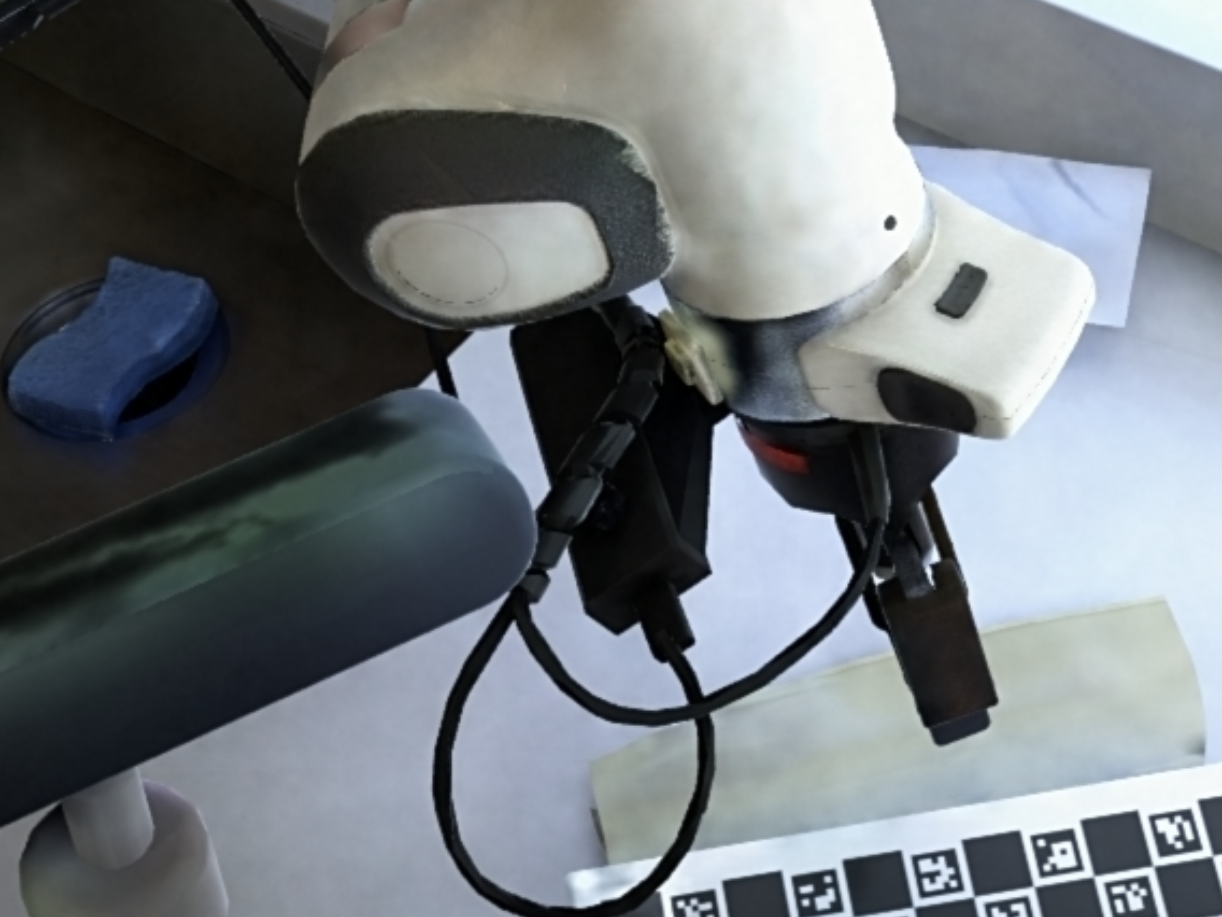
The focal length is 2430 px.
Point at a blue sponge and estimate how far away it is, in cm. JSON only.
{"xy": [119, 360], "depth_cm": 131.1}
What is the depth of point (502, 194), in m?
0.68
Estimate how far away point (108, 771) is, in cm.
40.1
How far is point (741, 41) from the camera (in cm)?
65.8
